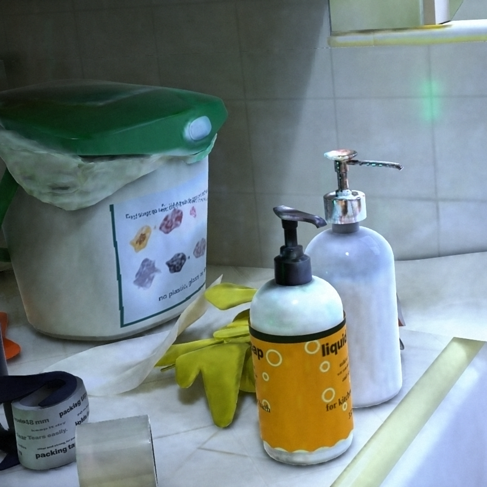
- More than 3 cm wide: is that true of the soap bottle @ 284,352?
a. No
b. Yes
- b.
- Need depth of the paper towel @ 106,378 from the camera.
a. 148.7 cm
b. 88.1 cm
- b.
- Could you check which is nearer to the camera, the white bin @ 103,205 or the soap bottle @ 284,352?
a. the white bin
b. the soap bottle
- b.
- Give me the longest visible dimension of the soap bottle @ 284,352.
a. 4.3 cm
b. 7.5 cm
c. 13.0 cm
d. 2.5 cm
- c.
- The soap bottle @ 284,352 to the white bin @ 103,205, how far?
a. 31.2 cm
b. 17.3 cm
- a.
